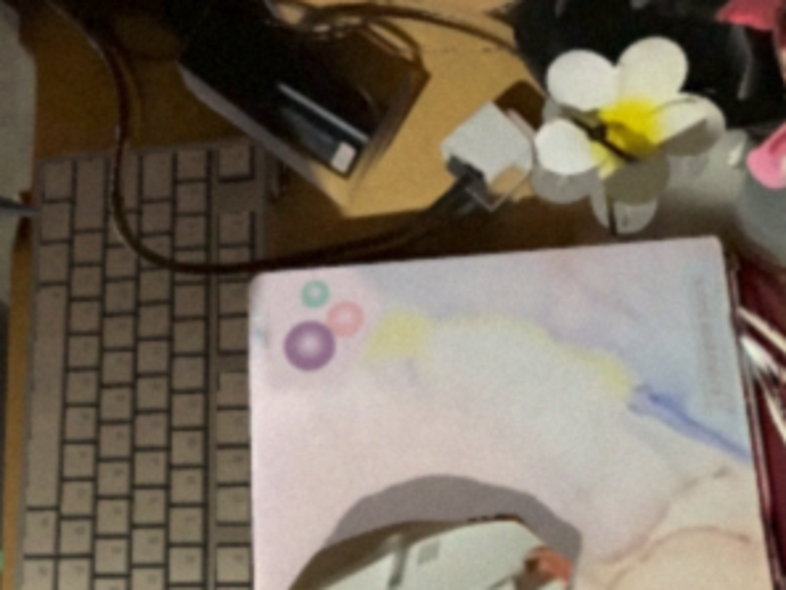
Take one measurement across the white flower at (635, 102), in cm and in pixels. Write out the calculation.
True size ≈ 8.5 cm
Edge pixels: (590, 200), (664, 40)
Apparent size = √((664 − 590)² + (200 − 40)²) = 176 px
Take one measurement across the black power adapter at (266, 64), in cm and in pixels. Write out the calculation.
True size ≈ 11.9 cm
Edge pixels: (199, 21), (383, 140)
Apparent size = √((383 − 199)² + (140 − 21)²) = 219 px
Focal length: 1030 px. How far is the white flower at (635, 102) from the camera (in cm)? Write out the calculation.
Distance from the camera = focal length × true size ÷ apparent size = 1030 × 8.5 ÷ 176 = 49.7 cm
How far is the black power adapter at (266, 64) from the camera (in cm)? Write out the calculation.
Distance from the camera = focal length × true size ÷ apparent size = 1030 × 11.9 ÷ 219 = 56.0 cm
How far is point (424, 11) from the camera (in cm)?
53.4
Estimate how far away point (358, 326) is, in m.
0.499
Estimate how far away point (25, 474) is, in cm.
54.3
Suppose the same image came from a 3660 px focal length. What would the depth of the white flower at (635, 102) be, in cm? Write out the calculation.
Distance from the camera = focal length × true size ÷ apparent size = 3660 × 8.5 ÷ 176 = 176.8 cm
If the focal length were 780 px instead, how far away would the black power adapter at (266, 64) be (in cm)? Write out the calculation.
Distance from the camera = focal length × true size ÷ apparent size = 780 × 11.9 ÷ 219 = 42.4 cm
